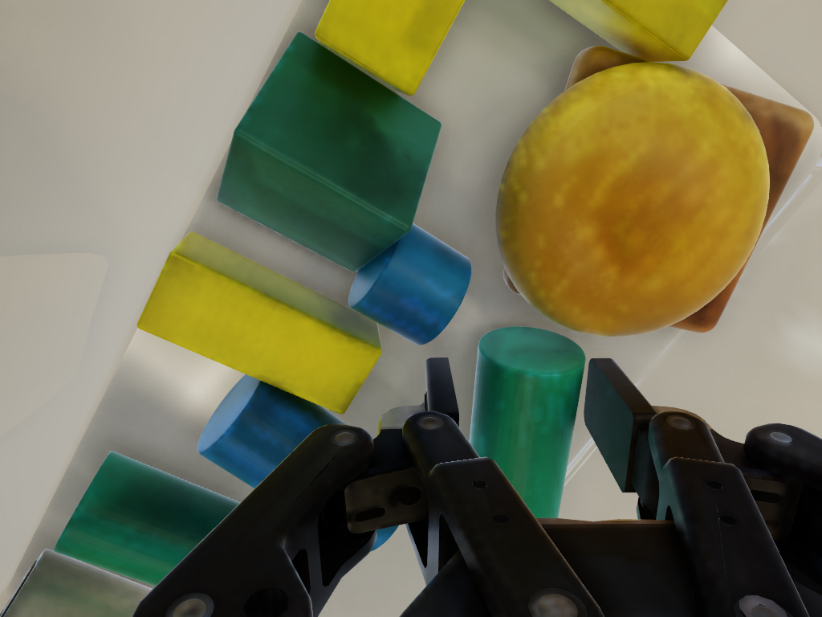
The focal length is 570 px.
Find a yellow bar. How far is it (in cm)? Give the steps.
Position in the image: (265, 346)
Edges: (159, 276), (367, 376)
Span in pixels = √((367 − 159)² + (376 − 276)²) = 231 px
True span ≈ 6.0 cm
Distance from the camera = focal length × true span ÷ span in pixels = 570 × 6.0 ÷ 231 = 14.8 cm
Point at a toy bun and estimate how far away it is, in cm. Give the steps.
Position in the image: (661, 240)
Edges: (538, 115), (727, 285)
Span in pixels = √((727 − 538)² + (285 − 115)²) = 254 px
True span ≈ 6.5 cm
Distance from the camera = focal length × true span ÷ span in pixels = 570 × 6.5 ÷ 254 = 14.6 cm
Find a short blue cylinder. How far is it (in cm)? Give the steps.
Position in the image: (402, 275)
Edges: (384, 326), (439, 239)
Span in pixels = √((439 − 384)² + (326 − 239)²) = 103 px
True span ≈ 2.7 cm
Distance from the camera = focal length × true span ÷ span in pixels = 570 × 2.7 ÷ 103 = 14.9 cm
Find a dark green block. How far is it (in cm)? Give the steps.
Position in the image: (331, 149)
Edges: (248, 109), (414, 216)
Span in pixels = √((414 − 248)² + (216 − 109)²) = 197 px
True span ≈ 4.3 cm
Distance from the camera = focal length × true span ÷ span in pixels = 570 × 4.3 ÷ 197 = 12.4 cm
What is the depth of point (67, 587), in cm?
17.3
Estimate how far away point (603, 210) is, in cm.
13.1
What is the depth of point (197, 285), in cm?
14.2
